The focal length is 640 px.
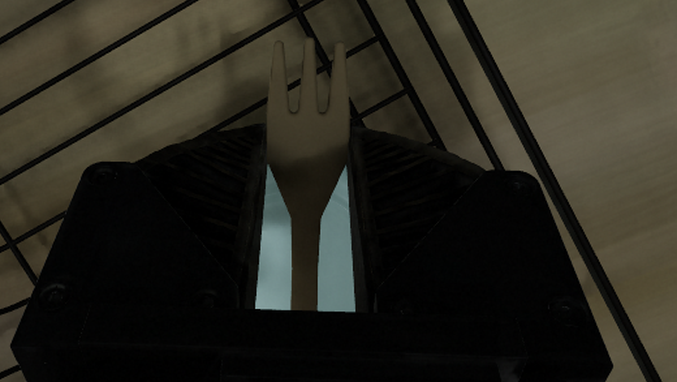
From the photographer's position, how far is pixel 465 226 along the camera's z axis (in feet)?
0.474

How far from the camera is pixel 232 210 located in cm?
15.9

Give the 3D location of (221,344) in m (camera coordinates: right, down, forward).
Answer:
(-0.019, 0.024, 0.103)

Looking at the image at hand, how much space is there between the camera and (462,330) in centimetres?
10.8

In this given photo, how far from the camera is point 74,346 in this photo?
11.7 cm

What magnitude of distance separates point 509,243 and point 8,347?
0.274 meters

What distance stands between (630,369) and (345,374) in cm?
29.0

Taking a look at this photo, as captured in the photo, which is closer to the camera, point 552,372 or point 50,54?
point 552,372

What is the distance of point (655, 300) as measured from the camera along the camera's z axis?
13.40 inches

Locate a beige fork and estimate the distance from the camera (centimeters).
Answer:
(319, 145), 19.7 centimeters

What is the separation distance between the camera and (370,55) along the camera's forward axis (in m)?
0.299

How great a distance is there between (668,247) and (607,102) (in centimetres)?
7.9

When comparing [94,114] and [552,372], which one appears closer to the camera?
[552,372]

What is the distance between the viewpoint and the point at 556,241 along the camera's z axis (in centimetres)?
14.3

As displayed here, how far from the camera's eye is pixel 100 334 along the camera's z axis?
0.103 metres

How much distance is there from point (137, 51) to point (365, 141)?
0.481 feet

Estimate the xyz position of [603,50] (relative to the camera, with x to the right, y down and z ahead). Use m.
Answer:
(0.123, -0.067, 0.309)
